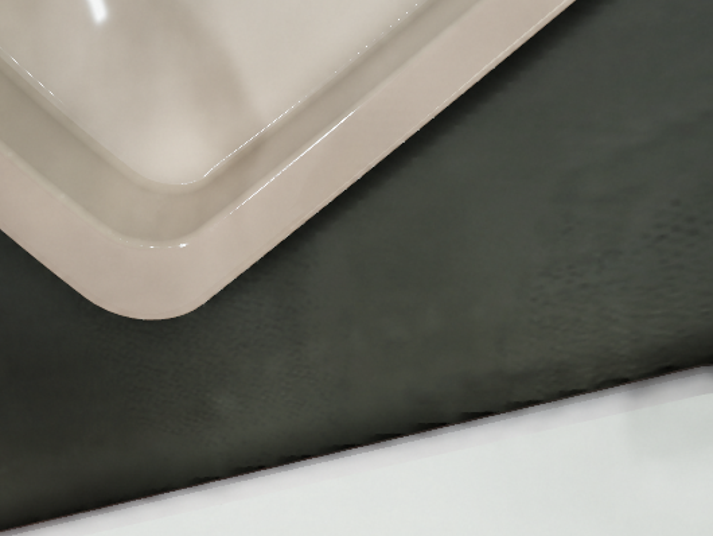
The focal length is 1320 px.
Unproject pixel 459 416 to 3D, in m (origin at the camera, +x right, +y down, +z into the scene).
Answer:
(0.017, 0.025, 0.222)

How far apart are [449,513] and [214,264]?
0.190ft

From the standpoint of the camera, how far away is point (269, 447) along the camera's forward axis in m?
0.233

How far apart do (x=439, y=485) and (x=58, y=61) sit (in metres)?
0.093

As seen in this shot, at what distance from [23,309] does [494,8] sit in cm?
10.3

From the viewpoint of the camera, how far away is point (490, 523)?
22.0cm

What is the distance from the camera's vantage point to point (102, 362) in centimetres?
23.5

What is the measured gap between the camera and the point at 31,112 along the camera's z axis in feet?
0.700

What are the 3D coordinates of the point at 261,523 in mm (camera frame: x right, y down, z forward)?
(-17, 45, 231)

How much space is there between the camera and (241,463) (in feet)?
0.775

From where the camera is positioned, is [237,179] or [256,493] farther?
[256,493]

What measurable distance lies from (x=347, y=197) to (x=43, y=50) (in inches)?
2.14

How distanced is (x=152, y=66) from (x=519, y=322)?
0.071m

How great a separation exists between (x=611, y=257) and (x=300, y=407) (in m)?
0.060

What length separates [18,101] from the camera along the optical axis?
21.3 centimetres

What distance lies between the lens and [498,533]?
0.220m

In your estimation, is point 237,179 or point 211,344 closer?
point 237,179

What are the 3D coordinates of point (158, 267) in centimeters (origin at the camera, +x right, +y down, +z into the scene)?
(-3.2, 0.0, 21.3)

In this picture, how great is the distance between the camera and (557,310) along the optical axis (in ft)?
0.693

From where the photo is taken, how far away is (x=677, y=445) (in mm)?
207
